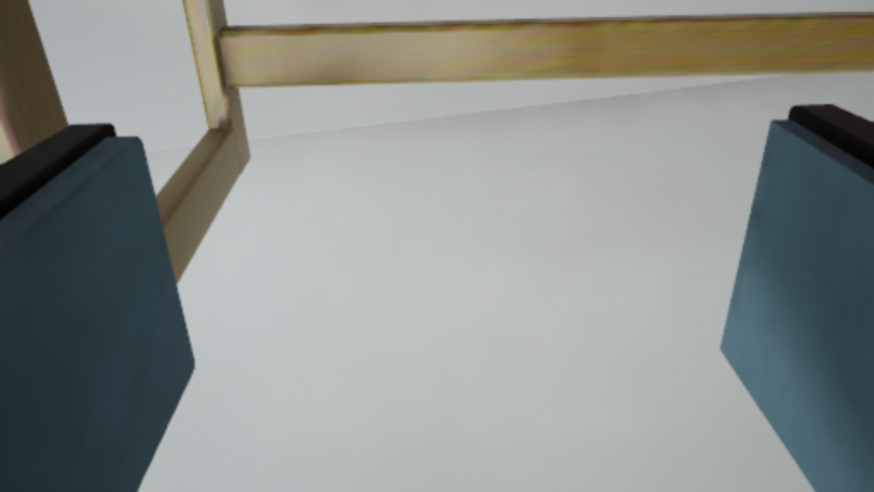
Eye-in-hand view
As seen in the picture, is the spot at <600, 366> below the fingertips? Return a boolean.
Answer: true
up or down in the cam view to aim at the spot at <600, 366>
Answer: down
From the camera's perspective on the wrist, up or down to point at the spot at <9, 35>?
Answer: up
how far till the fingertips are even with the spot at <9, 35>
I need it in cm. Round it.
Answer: 6 centimetres
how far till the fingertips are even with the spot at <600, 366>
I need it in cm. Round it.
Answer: 33 centimetres
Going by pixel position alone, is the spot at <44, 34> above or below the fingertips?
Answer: above
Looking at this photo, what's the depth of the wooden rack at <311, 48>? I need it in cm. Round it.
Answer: 23 centimetres
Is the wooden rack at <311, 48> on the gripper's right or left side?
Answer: left
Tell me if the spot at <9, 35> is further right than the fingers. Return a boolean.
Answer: false
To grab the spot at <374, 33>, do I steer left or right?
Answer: left
